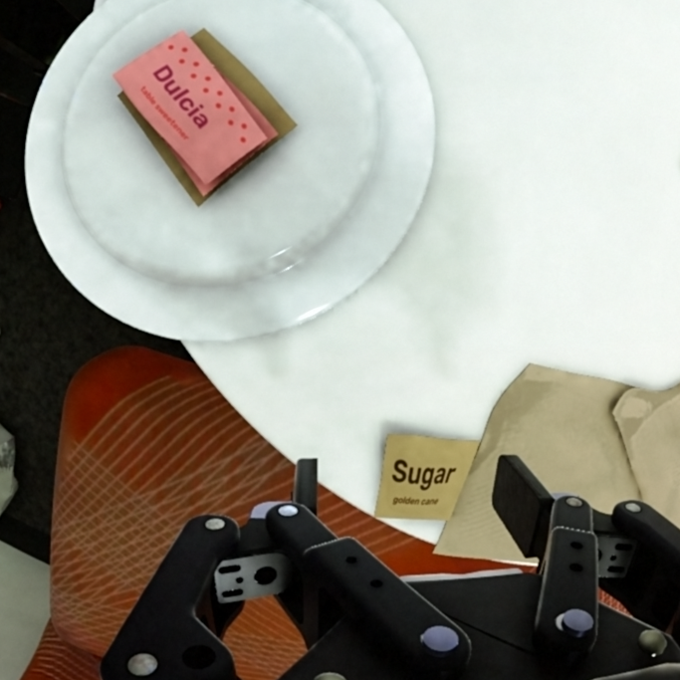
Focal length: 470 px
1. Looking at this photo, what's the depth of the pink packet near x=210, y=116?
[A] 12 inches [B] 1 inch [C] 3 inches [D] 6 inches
[D] 6 inches
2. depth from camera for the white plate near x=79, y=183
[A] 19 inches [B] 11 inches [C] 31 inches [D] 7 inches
[D] 7 inches
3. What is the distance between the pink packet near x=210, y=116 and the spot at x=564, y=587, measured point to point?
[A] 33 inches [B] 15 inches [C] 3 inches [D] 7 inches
[D] 7 inches
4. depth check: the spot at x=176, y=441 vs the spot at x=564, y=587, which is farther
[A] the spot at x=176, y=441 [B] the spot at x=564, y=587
[A] the spot at x=176, y=441
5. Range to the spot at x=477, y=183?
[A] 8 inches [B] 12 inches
[A] 8 inches
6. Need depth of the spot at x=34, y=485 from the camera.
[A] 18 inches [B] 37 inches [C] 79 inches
[B] 37 inches
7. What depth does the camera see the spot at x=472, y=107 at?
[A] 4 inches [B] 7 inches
[B] 7 inches
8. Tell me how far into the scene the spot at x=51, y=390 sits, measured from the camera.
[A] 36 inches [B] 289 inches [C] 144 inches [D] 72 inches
[A] 36 inches
